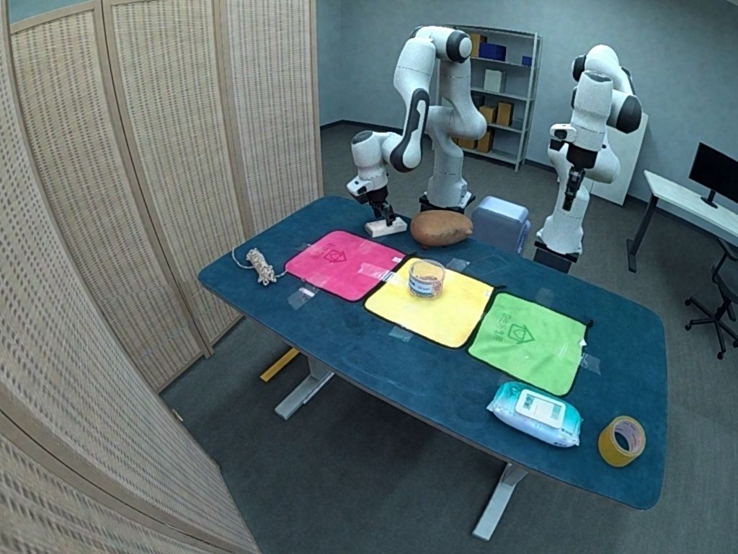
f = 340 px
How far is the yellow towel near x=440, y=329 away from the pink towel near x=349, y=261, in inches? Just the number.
14.5
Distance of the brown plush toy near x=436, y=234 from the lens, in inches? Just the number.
40.8
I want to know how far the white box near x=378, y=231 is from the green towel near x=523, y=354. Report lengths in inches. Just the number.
24.6
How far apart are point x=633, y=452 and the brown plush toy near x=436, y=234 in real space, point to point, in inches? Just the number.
31.7
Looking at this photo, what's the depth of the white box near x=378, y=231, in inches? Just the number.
45.3
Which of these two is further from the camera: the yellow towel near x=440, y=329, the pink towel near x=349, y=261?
pink towel
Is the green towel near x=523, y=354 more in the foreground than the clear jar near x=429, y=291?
Yes.
